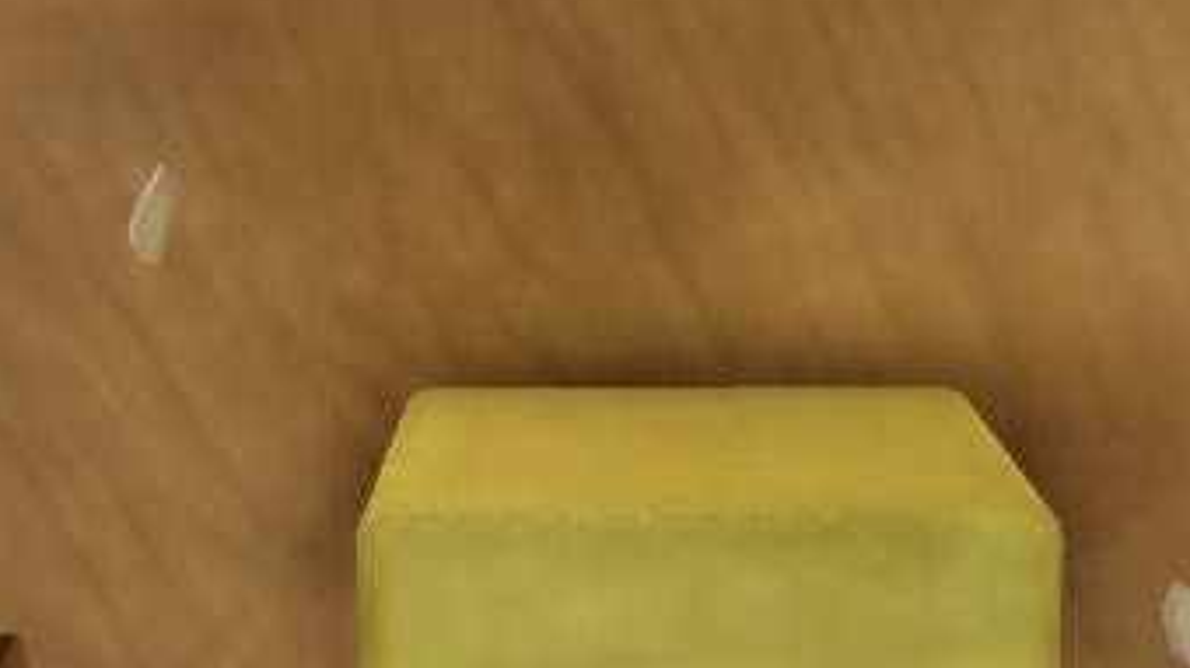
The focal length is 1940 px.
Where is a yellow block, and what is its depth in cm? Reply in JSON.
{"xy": [505, 582], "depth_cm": 10.2}
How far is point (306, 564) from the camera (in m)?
0.133
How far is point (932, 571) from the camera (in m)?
0.101
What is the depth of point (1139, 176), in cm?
12.8
